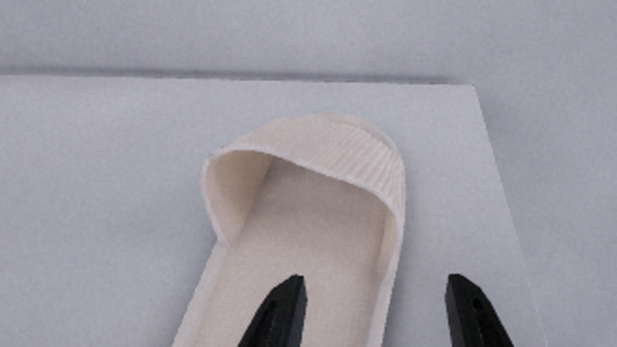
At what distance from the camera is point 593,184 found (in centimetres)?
37.4

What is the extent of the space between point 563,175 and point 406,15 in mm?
247

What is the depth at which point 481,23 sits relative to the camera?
315 mm

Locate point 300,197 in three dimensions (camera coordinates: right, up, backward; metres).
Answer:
(0.000, -0.016, -0.228)

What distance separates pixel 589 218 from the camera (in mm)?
400

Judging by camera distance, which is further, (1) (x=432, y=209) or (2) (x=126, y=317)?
(1) (x=432, y=209)

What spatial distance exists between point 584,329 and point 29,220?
0.705 m

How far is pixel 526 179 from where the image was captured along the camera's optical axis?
1.281ft

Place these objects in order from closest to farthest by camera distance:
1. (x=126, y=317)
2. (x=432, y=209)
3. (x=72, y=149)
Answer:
(x=126, y=317)
(x=432, y=209)
(x=72, y=149)

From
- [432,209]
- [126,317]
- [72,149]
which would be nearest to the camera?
[126,317]

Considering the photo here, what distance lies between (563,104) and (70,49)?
1.597 feet

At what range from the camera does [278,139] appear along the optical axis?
0.190 meters

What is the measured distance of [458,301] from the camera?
8.7 cm

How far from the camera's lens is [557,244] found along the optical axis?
0.434 metres

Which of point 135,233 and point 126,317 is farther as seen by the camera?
point 135,233

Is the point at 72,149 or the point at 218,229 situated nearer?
the point at 218,229

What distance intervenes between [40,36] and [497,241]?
0.458 m

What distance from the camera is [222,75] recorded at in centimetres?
40.8

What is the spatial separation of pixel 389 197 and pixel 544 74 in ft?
0.876

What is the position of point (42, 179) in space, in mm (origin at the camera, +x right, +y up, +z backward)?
(-172, -7, -294)

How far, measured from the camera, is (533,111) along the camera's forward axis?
34.6 cm

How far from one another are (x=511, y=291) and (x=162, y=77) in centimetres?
38.5

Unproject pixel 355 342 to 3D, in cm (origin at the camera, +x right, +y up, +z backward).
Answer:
(2.1, -7.0, -14.7)
